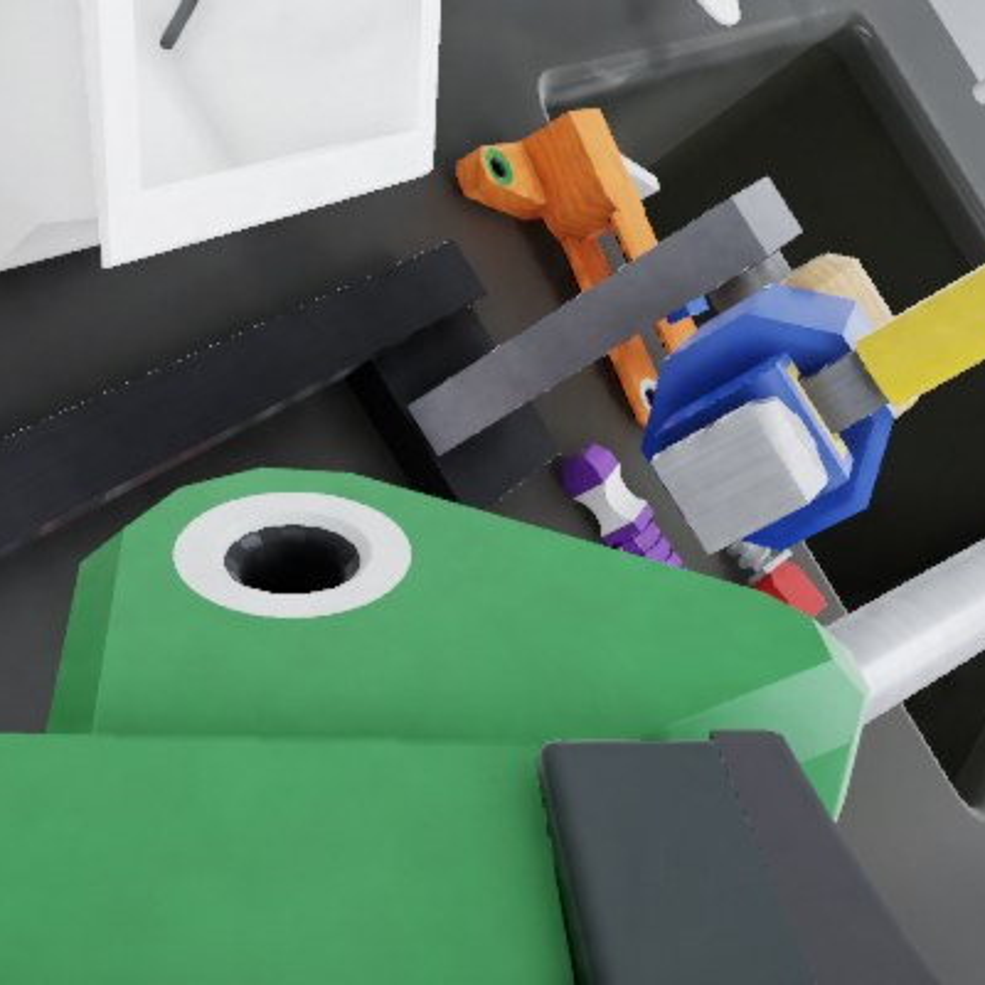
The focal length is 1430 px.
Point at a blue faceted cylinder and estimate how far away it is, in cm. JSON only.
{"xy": [707, 414], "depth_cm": 31.8}
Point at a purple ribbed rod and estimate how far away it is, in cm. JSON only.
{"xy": [587, 471], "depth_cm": 54.2}
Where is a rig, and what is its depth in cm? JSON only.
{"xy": [493, 429], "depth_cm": 50.9}
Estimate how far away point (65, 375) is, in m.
0.41
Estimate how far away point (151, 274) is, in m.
0.45
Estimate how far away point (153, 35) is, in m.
0.50
